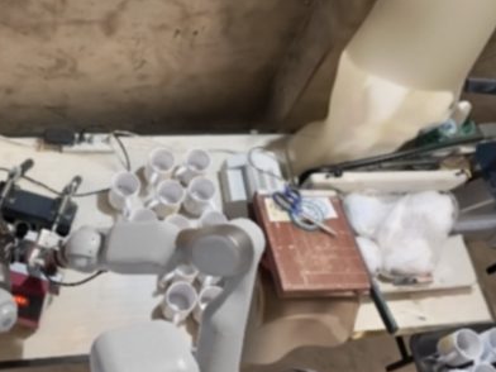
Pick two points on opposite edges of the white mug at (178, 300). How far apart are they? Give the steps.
Physical size: about 11.6 cm
Edges: (167, 318), (189, 284)
Size in pixels = sqrt((189 - 167)^2 + (318 - 284)^2) = 40 px
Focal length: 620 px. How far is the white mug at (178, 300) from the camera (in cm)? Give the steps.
Depth = focal length * physical size / size in pixels = 620 * 11.6 / 40 = 179.8 cm
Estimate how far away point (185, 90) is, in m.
2.087
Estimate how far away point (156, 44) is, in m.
1.862
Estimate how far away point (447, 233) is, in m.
1.895
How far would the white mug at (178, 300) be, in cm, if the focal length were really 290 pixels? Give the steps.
Depth = focal length * physical size / size in pixels = 290 * 11.6 / 40 = 84.1 cm
